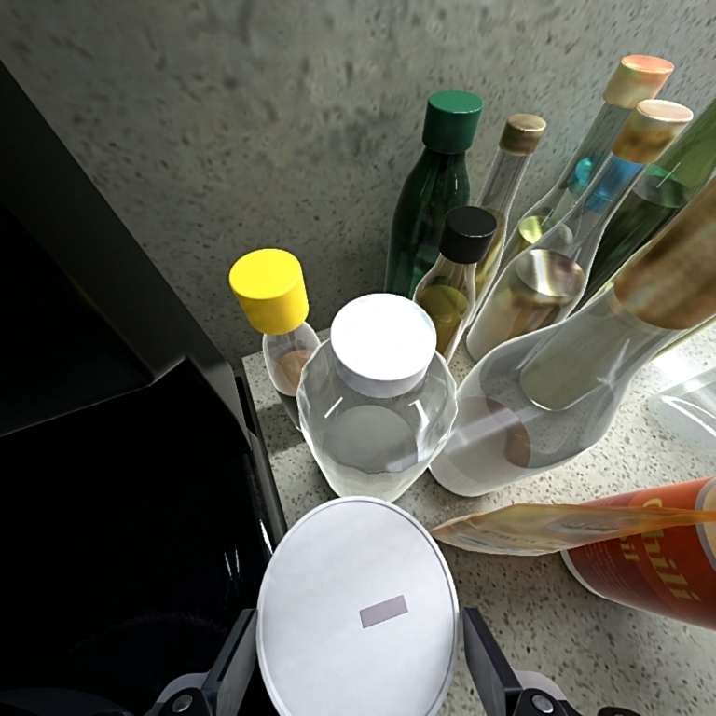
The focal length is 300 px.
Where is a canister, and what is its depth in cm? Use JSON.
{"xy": [359, 577], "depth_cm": 13.3}
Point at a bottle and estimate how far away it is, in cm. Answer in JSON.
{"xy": [556, 264], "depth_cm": 22.9}
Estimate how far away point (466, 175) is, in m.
0.208
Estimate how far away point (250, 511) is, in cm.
22.5
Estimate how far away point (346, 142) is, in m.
0.213
